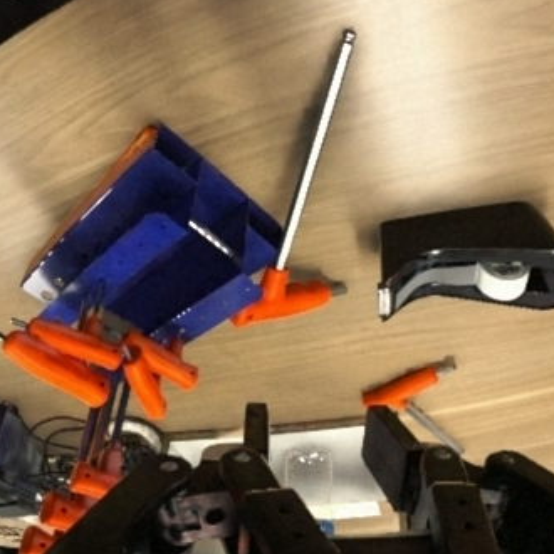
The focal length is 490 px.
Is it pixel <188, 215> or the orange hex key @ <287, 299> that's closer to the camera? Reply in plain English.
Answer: Going with pixel <188, 215>.
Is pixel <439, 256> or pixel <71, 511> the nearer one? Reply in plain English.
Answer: Pretty sure it's pixel <71, 511>.
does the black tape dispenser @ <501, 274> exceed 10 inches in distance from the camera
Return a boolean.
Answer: true
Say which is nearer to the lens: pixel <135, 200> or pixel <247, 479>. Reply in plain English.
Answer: Pixel <247, 479> sits closer.
